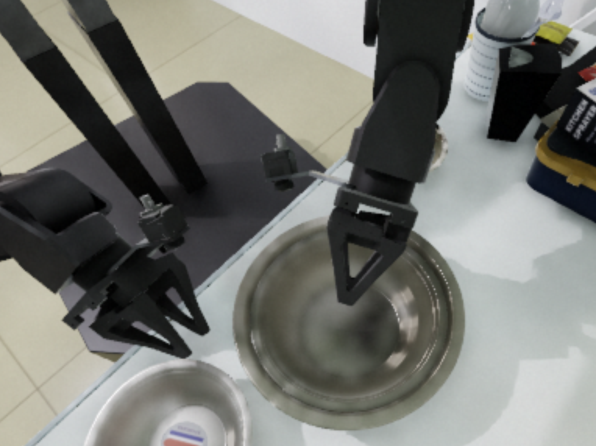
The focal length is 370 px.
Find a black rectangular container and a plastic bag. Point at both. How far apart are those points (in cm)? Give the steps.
Black rectangular container: pixel (514, 111), depth ≈ 54.8 cm
Plastic bag: pixel (510, 22), depth ≈ 53.0 cm
Offset across the image ≈ 11.9 cm
Depth offset = 54.8 - 53.0 = 1.8 cm
Distance = √(offset across the image² + depth offset²) = √(11.9² + 1.8²) = 12.0 cm
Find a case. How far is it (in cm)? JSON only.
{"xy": [582, 186], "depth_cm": 48.6}
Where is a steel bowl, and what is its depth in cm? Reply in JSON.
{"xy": [262, 378], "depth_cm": 37.2}
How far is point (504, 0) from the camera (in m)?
0.52
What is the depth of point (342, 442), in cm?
40.7
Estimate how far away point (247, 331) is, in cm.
40.0
